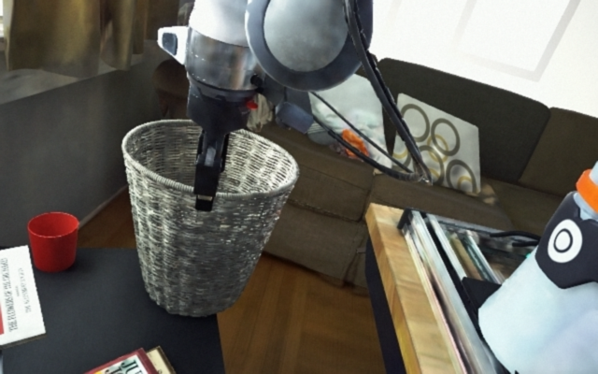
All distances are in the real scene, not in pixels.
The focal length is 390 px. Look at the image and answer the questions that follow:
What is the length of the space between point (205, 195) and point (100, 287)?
373 millimetres

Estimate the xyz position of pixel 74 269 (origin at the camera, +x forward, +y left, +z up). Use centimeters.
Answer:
(72.5, 41.4, -15.2)

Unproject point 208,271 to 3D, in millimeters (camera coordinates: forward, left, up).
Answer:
(622, 142, -134)

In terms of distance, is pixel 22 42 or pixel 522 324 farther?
pixel 22 42

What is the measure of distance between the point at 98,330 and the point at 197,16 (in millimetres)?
513

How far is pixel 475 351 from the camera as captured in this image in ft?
1.133

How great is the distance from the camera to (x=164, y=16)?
1343mm

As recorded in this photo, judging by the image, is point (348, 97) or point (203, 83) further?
point (348, 97)

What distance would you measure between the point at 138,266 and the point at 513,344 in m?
0.663

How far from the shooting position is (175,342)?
2.106 feet

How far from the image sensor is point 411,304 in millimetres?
435

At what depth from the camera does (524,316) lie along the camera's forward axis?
12.91 inches

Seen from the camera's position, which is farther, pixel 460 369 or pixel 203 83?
pixel 203 83

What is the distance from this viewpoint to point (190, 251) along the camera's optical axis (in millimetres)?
591

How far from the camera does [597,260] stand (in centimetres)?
28.0

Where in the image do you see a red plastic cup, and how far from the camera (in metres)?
(57, 239), 0.670 metres

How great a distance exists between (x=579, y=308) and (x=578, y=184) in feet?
0.312

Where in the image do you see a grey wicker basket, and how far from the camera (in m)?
(177, 297), 0.661 m

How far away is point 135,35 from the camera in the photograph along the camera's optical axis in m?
1.121
